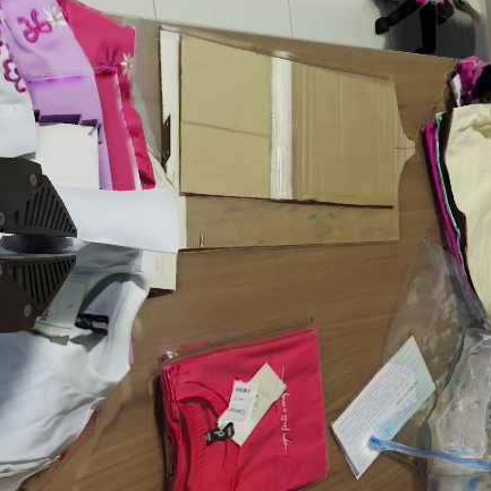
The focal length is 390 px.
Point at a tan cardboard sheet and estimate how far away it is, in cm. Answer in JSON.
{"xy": [315, 153], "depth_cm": 54.3}
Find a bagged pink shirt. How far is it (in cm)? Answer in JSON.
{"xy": [261, 429], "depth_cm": 47.4}
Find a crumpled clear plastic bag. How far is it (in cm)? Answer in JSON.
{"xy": [454, 482], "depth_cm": 60.7}
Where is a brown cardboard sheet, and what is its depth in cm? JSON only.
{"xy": [295, 227], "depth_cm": 52.9}
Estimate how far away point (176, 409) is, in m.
0.42
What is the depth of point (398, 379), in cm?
61.0
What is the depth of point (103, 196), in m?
0.27
